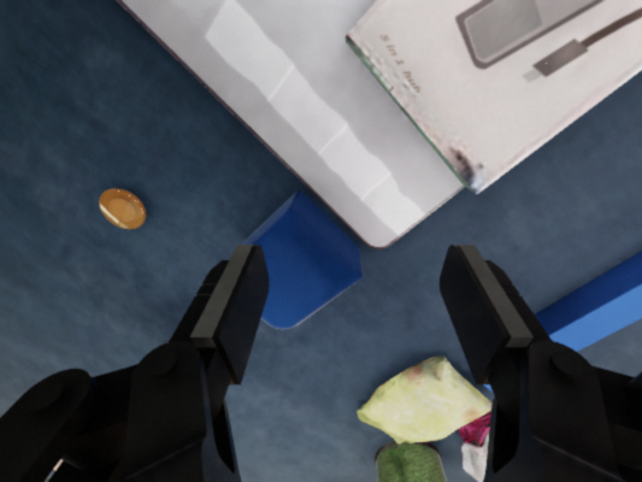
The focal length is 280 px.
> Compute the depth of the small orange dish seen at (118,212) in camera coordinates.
0.201 m
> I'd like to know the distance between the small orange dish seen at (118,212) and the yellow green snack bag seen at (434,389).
0.280 m
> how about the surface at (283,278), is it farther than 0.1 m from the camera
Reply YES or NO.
YES
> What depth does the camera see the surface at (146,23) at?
0.152 m
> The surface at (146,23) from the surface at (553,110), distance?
0.215 m
